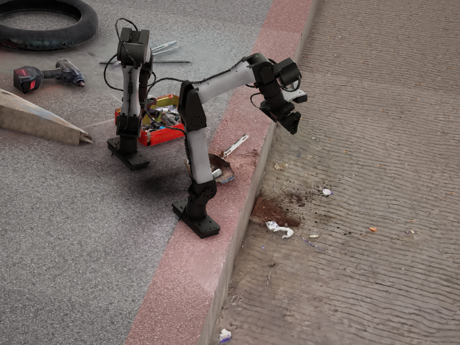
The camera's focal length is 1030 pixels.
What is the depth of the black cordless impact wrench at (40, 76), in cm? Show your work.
True size ≈ 26.2 cm
Endpoints: (13, 79), (80, 72)
Size in the image = √((80 − 13)² + (79 − 72)²) = 67 px
Distance from the camera = focal length × true size ÷ size in the image = 1030 × 26.2 ÷ 67 = 402.8 cm
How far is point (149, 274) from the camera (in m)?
3.029
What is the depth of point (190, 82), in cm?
303.2
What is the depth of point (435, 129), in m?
4.415
